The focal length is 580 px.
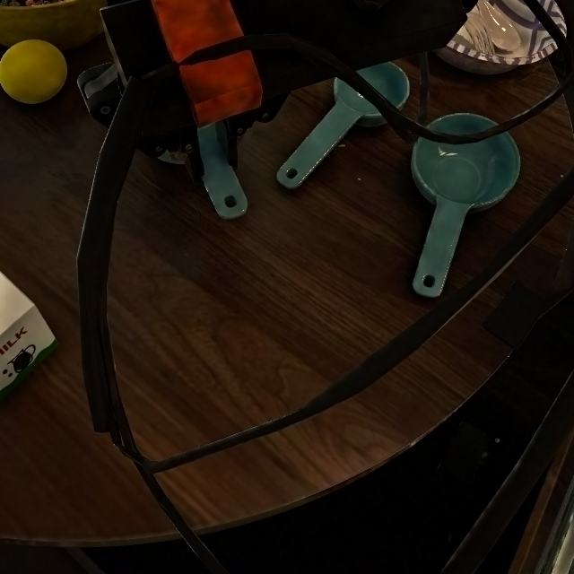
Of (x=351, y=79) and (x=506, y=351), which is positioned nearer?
(x=351, y=79)

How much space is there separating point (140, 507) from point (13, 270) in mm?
188

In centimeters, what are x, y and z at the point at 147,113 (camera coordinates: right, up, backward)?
(-4.7, 5.8, -19.6)

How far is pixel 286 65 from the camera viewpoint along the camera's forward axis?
0.211 m

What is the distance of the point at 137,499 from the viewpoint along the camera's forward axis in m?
0.339

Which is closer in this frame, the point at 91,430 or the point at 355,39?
the point at 355,39

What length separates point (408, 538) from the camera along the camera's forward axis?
1.356 meters

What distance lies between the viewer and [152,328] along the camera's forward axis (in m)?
0.393

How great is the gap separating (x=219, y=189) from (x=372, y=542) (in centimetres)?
118.4

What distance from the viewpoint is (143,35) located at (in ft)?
0.667

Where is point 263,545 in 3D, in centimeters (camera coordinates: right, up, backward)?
(-5.4, -58.7, -132.1)

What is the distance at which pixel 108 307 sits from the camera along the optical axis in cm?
39.8

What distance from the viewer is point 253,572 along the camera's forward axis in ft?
4.240

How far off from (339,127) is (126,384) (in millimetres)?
257

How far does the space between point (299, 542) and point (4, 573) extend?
63.3 cm

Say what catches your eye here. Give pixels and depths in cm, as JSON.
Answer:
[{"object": "yellow toy lemon", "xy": [28, 77], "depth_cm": 45.3}, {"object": "blue measuring cup", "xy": [324, 134], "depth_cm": 46.7}]

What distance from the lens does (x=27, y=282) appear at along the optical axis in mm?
403
